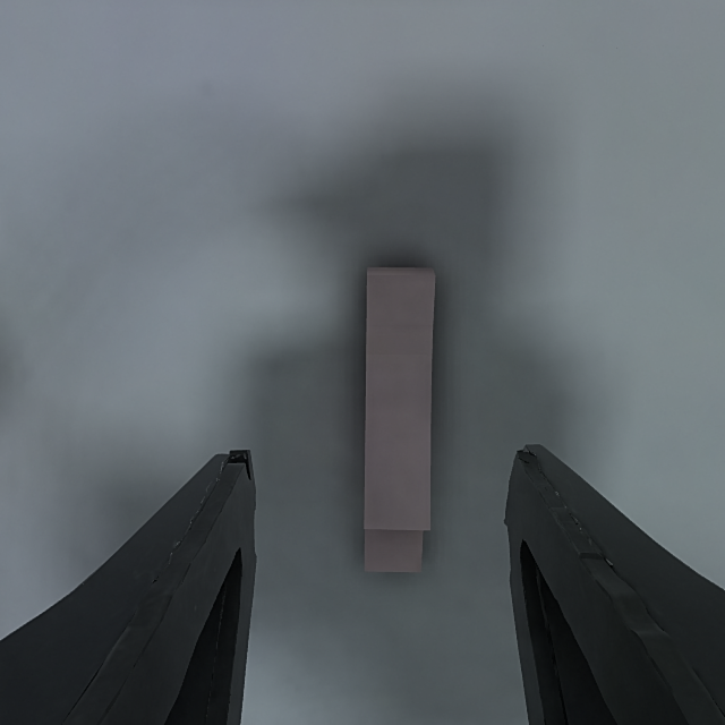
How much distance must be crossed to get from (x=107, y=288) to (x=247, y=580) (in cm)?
13.5

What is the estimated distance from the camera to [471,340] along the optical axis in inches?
8.11

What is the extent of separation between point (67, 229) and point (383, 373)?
0.103 m

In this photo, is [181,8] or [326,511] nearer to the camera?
[181,8]

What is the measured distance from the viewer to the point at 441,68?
177 mm

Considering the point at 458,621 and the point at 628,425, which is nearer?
the point at 628,425

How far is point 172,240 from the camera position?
19.6 cm

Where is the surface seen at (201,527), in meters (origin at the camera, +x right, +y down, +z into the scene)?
(-0.018, 0.019, 0.075)

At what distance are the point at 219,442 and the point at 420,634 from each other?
0.355 ft

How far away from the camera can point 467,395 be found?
21.3 cm

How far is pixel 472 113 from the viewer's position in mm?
181

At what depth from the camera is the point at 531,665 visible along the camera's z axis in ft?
0.282

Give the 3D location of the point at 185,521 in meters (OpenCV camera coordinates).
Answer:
(-0.021, 0.018, 0.076)

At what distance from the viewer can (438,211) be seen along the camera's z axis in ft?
0.627

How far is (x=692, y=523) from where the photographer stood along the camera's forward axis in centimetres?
23.0

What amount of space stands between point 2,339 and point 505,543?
0.182m

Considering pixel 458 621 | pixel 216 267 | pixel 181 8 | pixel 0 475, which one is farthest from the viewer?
pixel 458 621
